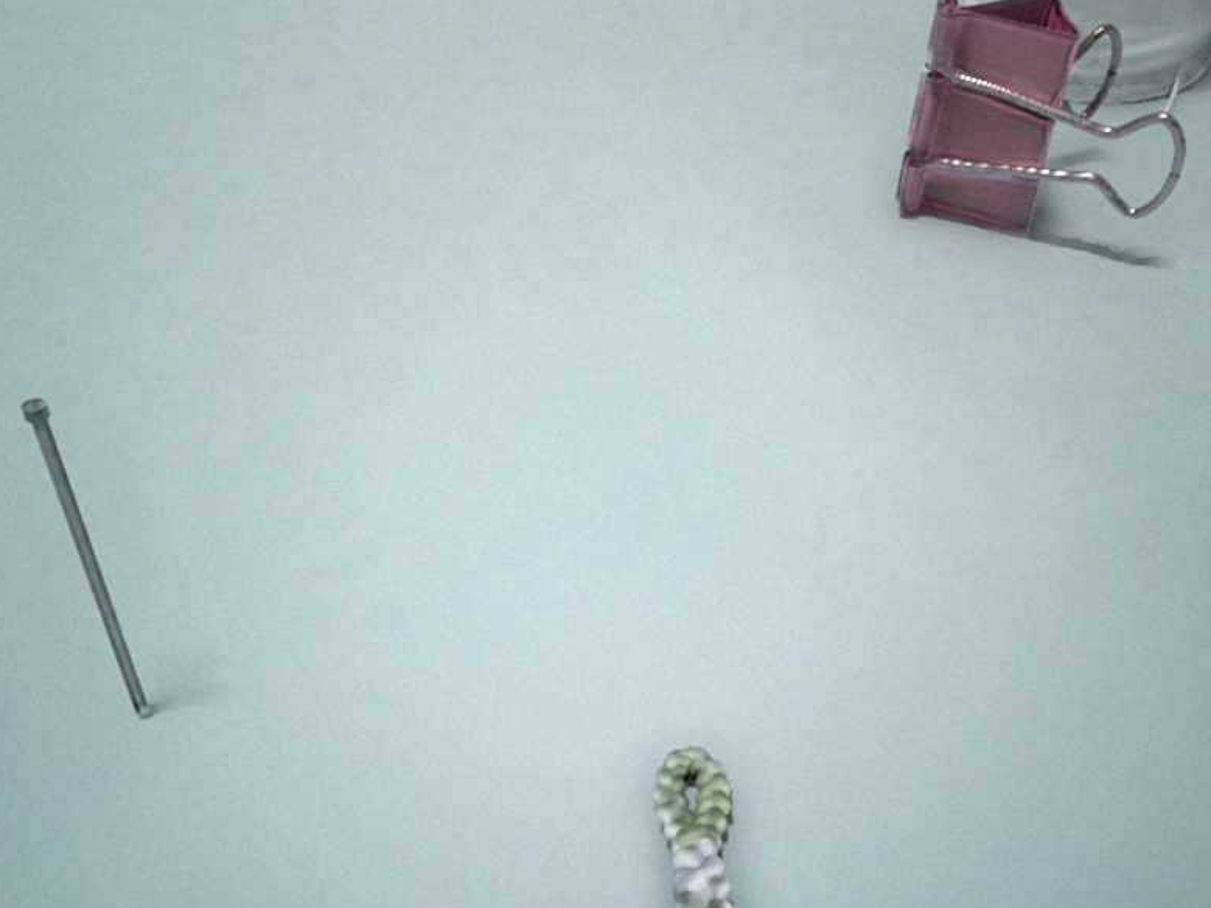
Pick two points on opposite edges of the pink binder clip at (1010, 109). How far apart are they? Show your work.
True size ≈ 4.0 cm
Opposite edges: (917, 94), (1185, 138)
Size in the image = √((1185 - 917)² + (138 - 94)²) = 272 px
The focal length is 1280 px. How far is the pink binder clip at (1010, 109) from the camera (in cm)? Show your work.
Depth = focal length × true size / size in the image = 1280 × 4.0 / 272 = 18.8 cm
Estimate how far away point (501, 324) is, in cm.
19.3
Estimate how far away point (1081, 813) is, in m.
0.136
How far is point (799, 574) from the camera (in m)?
0.159
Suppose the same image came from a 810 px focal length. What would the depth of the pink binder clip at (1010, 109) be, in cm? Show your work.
Depth = focal length × true size / size in the image = 810 × 4.0 / 272 = 11.9 cm
